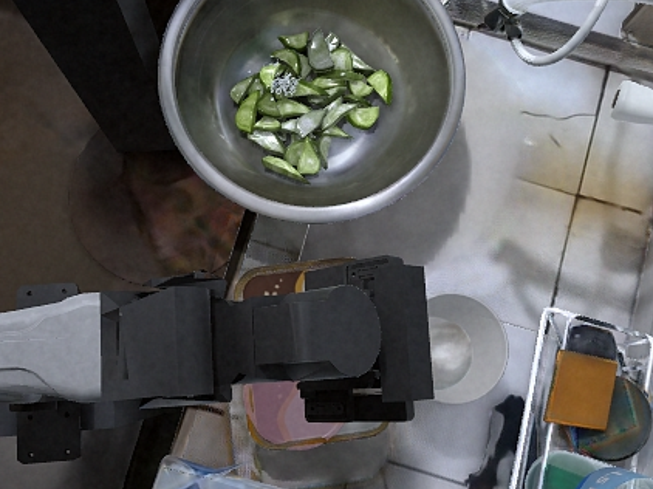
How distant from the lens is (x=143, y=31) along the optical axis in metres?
1.317

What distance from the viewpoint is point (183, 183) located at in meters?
1.768

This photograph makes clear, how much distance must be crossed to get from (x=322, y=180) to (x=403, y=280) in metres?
0.429

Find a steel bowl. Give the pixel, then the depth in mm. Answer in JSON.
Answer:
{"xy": [427, 42], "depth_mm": 918}

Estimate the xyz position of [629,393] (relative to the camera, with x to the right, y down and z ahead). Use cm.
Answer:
(33.9, 16.7, 87.4)

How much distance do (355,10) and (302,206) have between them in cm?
26.7

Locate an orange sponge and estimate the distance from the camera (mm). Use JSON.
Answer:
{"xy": [585, 379], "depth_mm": 874}

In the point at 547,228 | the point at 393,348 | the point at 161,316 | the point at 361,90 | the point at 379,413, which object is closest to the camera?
the point at 161,316

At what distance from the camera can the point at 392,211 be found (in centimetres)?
102.0

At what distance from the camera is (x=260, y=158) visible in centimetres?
93.7

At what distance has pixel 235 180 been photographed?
0.877 meters

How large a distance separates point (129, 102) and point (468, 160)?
0.728 metres

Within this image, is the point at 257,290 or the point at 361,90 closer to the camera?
the point at 257,290

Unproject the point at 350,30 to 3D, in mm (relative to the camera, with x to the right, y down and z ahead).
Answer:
(30, -270, 968)

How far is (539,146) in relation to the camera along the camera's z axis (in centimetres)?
104.9

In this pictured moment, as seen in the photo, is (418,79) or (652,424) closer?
(652,424)

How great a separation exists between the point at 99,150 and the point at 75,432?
3.358 ft

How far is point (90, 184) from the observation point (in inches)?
69.05

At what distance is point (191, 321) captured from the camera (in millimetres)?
473
